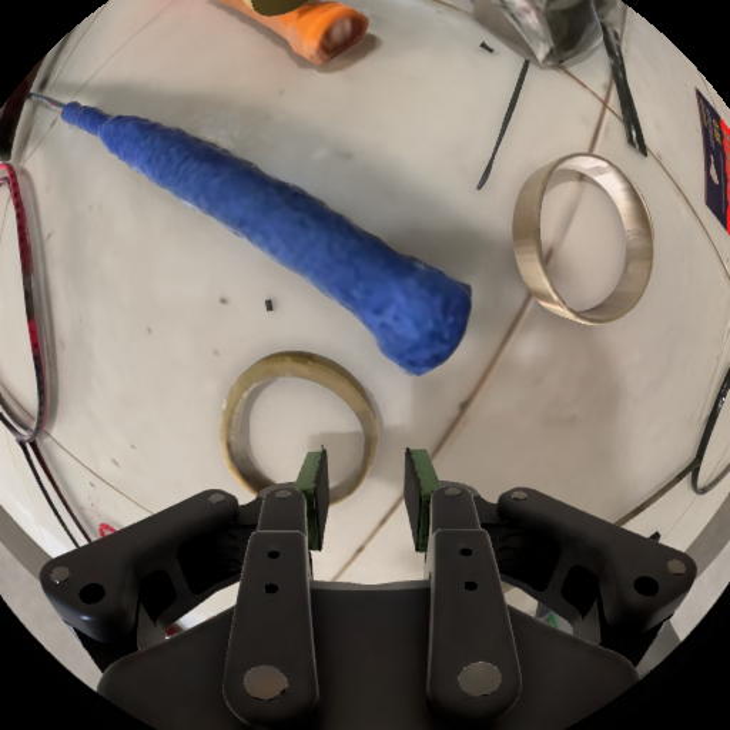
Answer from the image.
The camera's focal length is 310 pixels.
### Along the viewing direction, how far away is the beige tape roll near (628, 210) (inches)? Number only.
4.2

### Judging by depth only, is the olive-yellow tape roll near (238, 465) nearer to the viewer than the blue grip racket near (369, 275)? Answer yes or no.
no

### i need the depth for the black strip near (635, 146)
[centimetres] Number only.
9.9

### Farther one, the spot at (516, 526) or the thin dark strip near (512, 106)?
thin dark strip near (512, 106)

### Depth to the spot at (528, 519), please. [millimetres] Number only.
62

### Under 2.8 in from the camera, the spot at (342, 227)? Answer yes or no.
no

